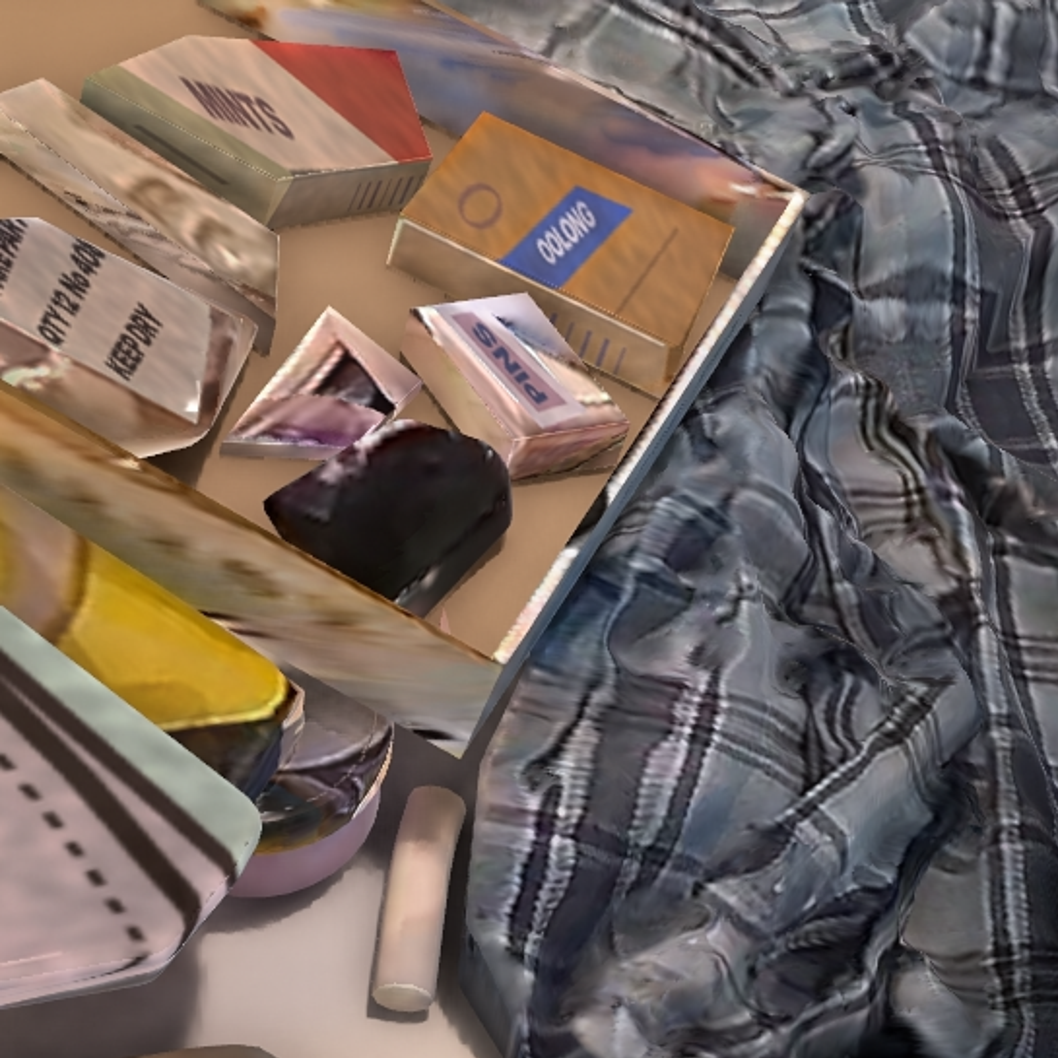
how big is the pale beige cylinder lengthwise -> roughly 0.058 metres
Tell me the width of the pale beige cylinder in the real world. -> roughly 0.015 metres
